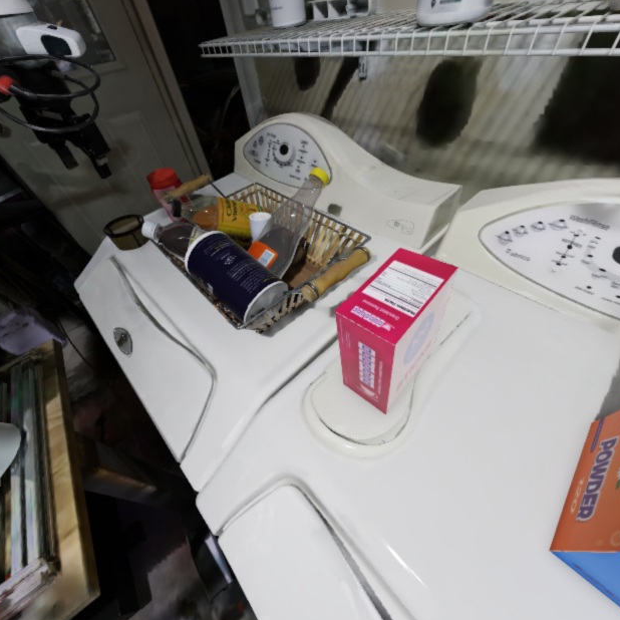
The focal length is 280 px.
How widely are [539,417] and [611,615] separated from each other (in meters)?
0.163

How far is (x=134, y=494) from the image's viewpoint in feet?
2.492

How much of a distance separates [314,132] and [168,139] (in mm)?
1460

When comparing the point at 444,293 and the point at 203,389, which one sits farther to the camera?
the point at 203,389

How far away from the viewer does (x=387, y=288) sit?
11.17 inches

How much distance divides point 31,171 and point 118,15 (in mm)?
841

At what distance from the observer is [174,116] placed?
1.689m

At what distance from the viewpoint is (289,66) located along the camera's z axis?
0.915 meters

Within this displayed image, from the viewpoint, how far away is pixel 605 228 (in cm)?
37.2

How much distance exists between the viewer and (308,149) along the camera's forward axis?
0.683m

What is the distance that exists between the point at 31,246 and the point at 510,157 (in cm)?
247.4

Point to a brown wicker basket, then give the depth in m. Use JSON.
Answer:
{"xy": [298, 280], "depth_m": 0.534}

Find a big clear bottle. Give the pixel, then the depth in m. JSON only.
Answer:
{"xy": [274, 236], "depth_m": 0.474}

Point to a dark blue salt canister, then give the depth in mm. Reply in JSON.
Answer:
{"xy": [207, 260], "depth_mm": 399}

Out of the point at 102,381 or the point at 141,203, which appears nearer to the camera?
the point at 102,381

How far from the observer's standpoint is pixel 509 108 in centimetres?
61.6

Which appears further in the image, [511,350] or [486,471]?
[511,350]

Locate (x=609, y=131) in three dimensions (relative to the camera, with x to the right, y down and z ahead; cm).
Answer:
(57.1, -33.9, 54.1)

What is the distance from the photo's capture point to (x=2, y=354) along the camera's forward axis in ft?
5.703

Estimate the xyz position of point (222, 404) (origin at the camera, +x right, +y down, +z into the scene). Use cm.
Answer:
(-13.1, 14.2, 42.0)
